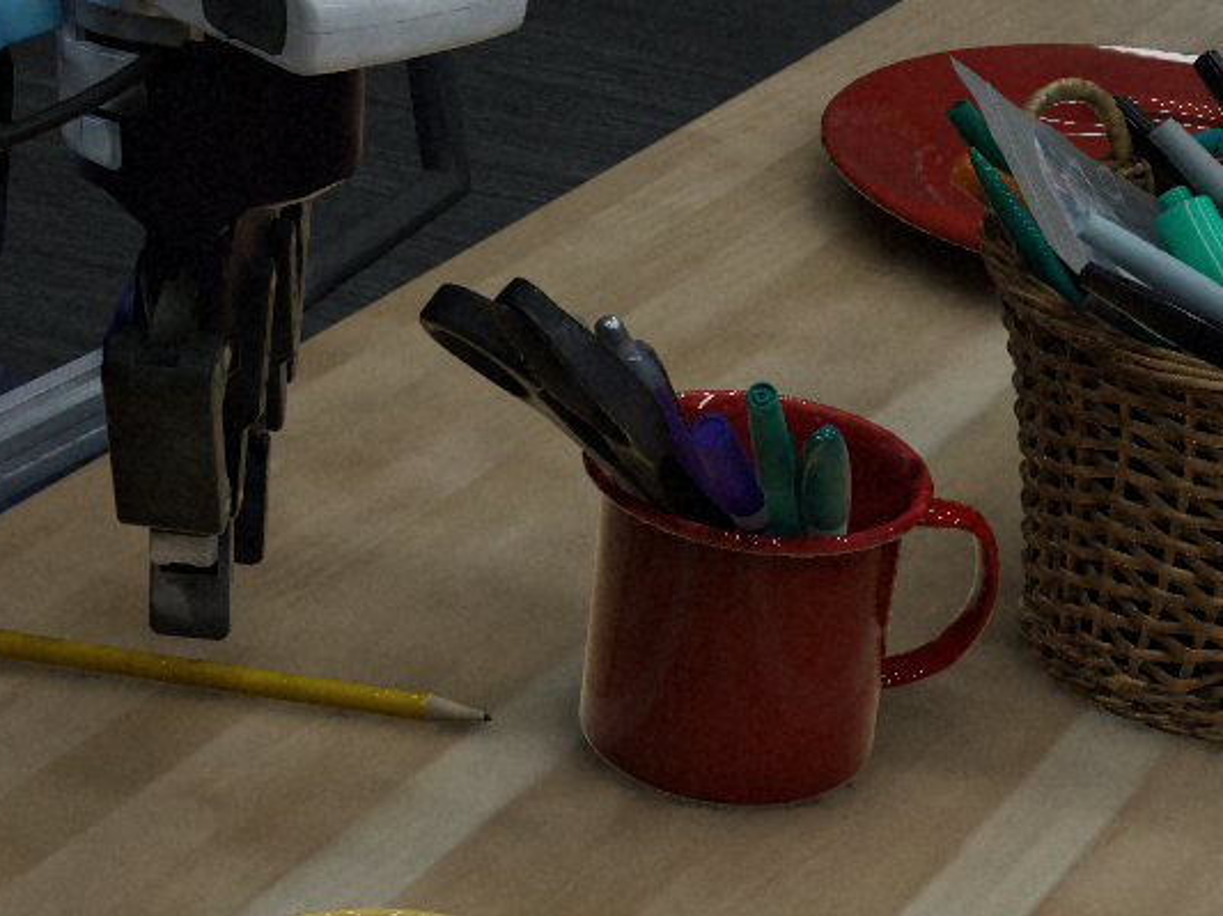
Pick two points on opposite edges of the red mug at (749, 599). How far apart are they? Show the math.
Physical size: about 11.1 cm
Opposite edges: (592, 598), (995, 602)
Size in pixels = sqrt((995 - 592)^2 + (602 - 598)^2) = 403 px
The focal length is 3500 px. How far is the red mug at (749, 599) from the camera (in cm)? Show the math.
Depth = focal length * physical size / size in pixels = 3500 * 11.1 / 403 = 96.4 cm
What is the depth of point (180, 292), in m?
0.861
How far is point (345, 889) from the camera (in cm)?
86.3
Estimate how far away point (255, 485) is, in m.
0.950
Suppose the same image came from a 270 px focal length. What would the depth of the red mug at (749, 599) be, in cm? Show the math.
Depth = focal length * physical size / size in pixels = 270 * 11.1 / 403 = 7.4 cm
